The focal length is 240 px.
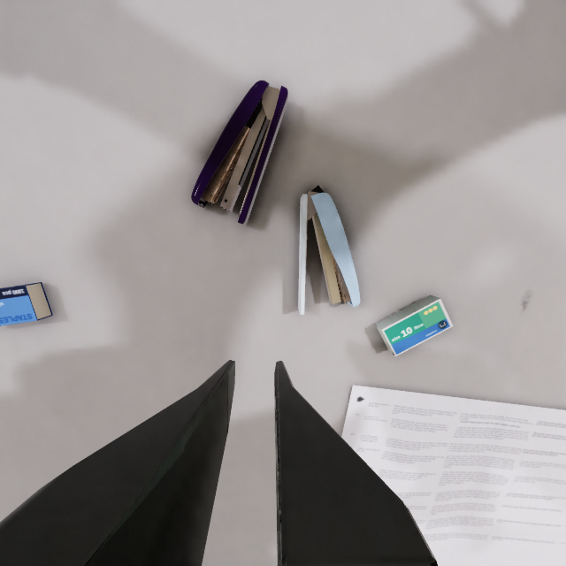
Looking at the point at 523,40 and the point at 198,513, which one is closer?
the point at 198,513

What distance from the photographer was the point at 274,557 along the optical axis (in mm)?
251

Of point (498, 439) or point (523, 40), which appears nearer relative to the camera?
point (523, 40)

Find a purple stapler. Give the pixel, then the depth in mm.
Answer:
(255, 108), 156 mm

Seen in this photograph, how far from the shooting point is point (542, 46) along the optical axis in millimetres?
170

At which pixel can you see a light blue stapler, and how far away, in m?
(315, 202), 0.168 m

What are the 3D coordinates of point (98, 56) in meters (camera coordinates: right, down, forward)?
(-0.129, -0.158, 0.164)

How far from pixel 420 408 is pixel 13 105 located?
40.5 centimetres

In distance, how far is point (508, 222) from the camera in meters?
0.19

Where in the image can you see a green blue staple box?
[415, 329]

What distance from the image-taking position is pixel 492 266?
7.81 inches

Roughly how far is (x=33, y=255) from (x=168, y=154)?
136 mm

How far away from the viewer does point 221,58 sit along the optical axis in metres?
0.17

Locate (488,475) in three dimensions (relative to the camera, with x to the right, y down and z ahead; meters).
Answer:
(0.205, 0.192, 0.235)

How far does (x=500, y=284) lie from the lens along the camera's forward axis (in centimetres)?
20.1

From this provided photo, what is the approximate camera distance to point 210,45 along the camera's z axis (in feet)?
0.54

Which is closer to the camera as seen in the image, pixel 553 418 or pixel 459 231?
pixel 459 231

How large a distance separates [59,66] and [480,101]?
0.997 feet

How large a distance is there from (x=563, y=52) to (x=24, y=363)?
490 mm

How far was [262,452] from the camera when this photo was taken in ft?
0.74
